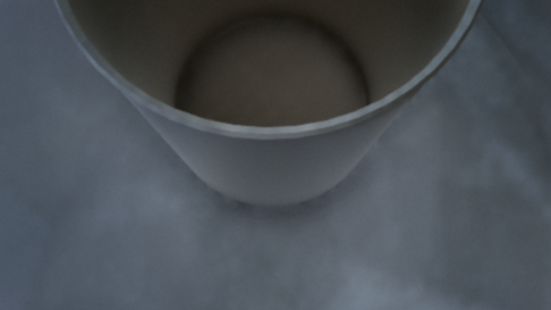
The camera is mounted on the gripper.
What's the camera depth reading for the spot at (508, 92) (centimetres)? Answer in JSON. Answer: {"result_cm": 20.4}
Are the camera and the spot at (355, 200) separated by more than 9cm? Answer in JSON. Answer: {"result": true}
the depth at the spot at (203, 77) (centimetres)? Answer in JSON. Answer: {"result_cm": 20.8}
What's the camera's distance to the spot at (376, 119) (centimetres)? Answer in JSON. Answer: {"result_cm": 11.3}
